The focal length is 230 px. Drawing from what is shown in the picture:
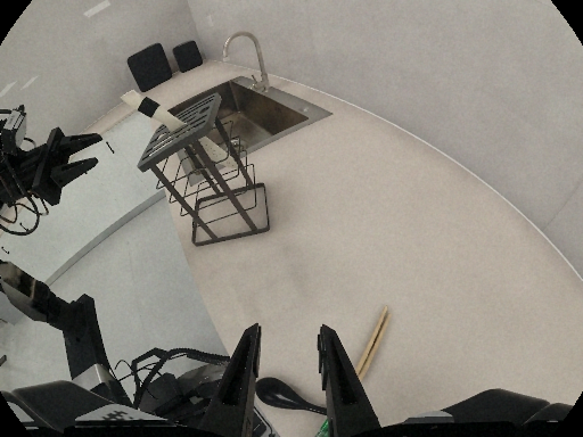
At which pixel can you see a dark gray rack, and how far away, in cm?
(205, 129), 24.1 cm

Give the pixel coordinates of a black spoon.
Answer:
(276,387)

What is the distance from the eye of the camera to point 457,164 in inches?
17.18

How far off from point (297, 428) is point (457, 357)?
0.233 m

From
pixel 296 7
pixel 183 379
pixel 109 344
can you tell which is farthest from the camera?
pixel 109 344

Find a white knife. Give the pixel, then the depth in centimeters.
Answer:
[153,109], 24.2 centimeters

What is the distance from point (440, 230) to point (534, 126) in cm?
27.7

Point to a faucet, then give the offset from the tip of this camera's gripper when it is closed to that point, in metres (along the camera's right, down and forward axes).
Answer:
(267,84), offset (-0.093, -0.575, 0.669)

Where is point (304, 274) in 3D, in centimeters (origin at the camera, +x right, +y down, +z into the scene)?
(2.0, 8.6, 34.8)

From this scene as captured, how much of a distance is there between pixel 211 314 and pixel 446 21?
0.667m

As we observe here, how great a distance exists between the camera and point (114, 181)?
1.375 m

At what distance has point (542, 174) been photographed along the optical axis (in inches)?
9.75

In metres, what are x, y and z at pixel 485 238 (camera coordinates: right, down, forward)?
(0.351, 0.036, 0.320)

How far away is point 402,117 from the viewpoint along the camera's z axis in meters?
0.515

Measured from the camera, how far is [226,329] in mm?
311

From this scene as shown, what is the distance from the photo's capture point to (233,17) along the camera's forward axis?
34.11 inches

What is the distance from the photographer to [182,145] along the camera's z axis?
247 mm

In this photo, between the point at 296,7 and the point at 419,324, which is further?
the point at 296,7

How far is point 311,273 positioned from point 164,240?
1.480m

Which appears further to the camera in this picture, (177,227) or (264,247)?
(177,227)

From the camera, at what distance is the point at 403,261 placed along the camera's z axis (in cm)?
33.2
